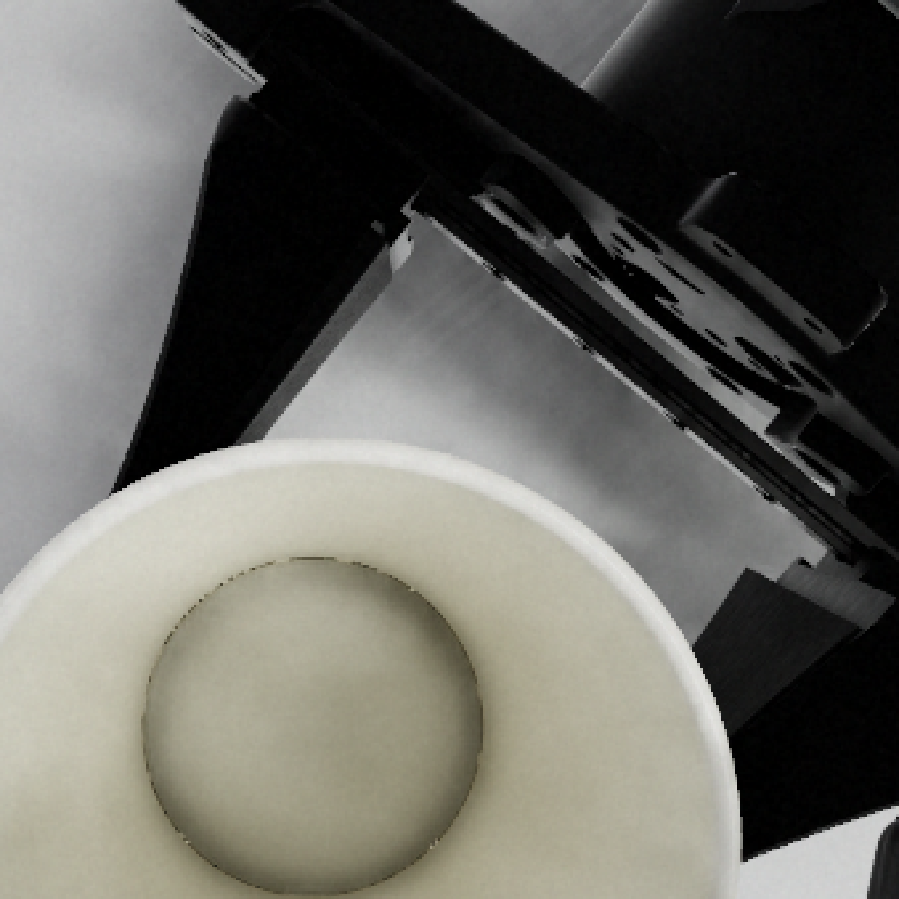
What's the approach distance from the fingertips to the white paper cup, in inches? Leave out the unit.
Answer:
3.2
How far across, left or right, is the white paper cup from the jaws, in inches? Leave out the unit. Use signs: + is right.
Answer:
0.1
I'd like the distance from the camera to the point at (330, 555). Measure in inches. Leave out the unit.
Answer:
8.1
